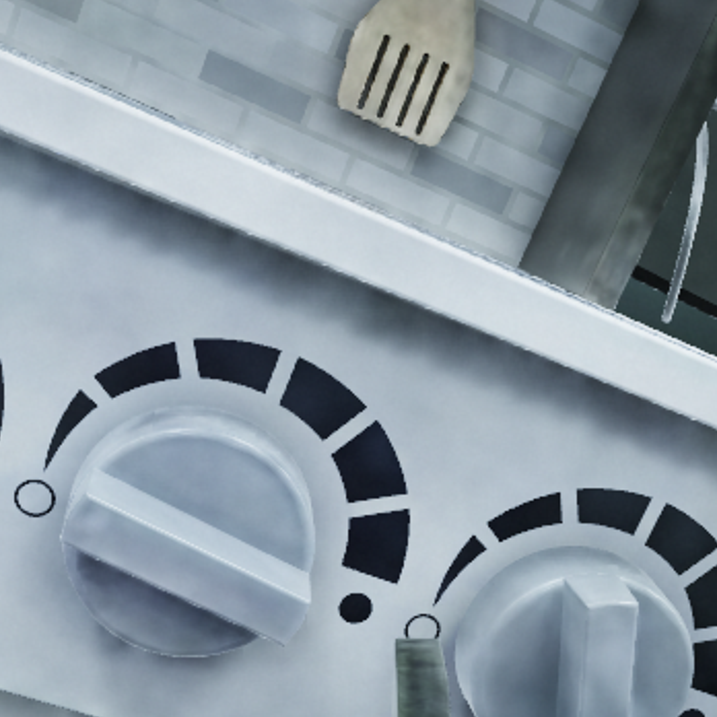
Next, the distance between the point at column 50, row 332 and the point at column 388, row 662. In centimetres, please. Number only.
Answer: 8.2
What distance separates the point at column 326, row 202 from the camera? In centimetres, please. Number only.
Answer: 15.1
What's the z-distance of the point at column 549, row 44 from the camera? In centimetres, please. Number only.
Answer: 43.2
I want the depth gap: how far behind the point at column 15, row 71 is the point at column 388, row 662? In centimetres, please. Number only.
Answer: 4.0
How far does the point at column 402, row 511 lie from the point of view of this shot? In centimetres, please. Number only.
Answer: 17.8
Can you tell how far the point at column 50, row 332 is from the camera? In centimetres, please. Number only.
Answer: 16.6
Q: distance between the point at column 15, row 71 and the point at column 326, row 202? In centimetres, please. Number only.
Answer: 4.4
